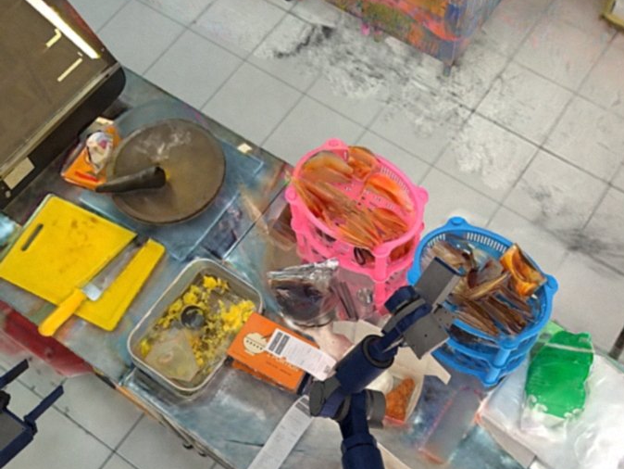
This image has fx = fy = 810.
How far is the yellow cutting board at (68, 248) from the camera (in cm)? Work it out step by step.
Actual size ≈ 24.6 cm
Endpoints: (34, 294), (94, 214)
Size in the image = sqrt((94 - 34)^2 + (294 - 214)^2) = 100 px
Distance from the camera = focal length * actual size / size in the image = 810 * 24.6 / 100 = 199.3 cm
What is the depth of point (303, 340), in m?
1.782
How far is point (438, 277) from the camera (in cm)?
131.1
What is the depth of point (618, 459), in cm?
175.6
